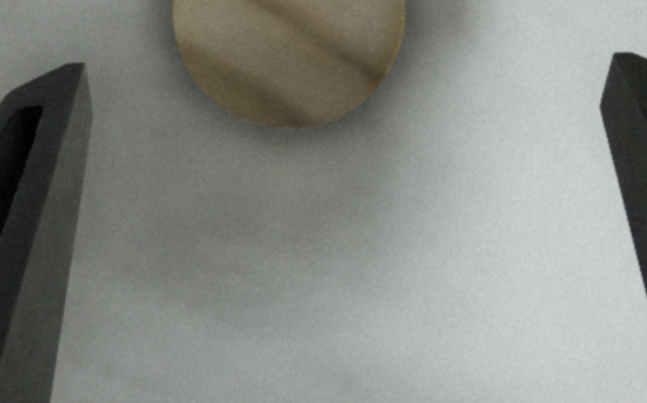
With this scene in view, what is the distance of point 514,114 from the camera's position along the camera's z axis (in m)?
0.16

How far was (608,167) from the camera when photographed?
0.539 ft

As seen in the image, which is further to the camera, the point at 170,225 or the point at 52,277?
the point at 170,225

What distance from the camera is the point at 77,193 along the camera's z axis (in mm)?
113

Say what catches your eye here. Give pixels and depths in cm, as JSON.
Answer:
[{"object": "small wooden disc", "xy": [276, 17], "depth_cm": 13.5}]

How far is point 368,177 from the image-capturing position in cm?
16.3

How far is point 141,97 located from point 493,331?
0.228 feet

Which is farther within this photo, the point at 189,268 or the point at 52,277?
the point at 189,268

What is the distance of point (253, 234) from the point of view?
0.540 feet

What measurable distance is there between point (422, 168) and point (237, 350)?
4.3cm

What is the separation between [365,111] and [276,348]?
0.139ft

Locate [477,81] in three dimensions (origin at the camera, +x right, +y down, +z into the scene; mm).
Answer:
(24, -19, 160)

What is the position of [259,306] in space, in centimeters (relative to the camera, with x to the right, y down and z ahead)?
(-1.1, 1.7, 16.7)

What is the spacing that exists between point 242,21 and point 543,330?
0.07 metres

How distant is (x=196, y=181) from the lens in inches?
6.38

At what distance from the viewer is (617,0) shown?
0.16m

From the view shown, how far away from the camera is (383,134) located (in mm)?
162
